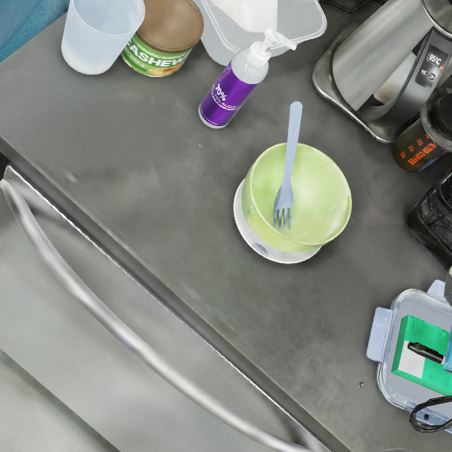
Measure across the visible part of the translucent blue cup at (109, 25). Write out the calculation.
Actual size ≈ 8.9 cm
Opposite edges: (66, 17), (136, 31)
Size in the image = √((136 - 66)² + (31 - 17)²) = 71 px
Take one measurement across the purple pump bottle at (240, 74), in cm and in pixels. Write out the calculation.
Actual size ≈ 4.6 cm
Opposite edges: (228, 64), (255, 88)
Size in the image = √((255 - 228)² + (88 - 64)²) = 36 px
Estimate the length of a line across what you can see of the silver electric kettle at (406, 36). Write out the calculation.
Actual size ≈ 13.6 cm
Opposite edges: (380, 7), (446, 79)
Size in the image = √((446 - 380)² + (79 - 7)²) = 98 px
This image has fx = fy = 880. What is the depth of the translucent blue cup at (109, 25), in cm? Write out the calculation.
Depth = focal length × actual size / size in the image = 880 × 8.9 / 71 = 110.3 cm
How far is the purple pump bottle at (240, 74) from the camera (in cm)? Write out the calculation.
Depth = focal length × actual size / size in the image = 880 × 4.6 / 36 = 112.4 cm
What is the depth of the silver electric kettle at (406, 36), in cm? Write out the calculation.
Depth = focal length × actual size / size in the image = 880 × 13.6 / 98 = 122.1 cm
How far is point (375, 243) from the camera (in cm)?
126.0
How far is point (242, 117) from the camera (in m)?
1.240
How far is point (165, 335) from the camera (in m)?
1.192
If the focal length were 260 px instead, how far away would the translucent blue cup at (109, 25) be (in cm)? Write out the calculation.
Depth = focal length × actual size / size in the image = 260 × 8.9 / 71 = 32.6 cm
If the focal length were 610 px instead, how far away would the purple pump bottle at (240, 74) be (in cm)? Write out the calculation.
Depth = focal length × actual size / size in the image = 610 × 4.6 / 36 = 77.9 cm
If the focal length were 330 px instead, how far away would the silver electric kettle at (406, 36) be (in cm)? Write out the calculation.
Depth = focal length × actual size / size in the image = 330 × 13.6 / 98 = 45.8 cm
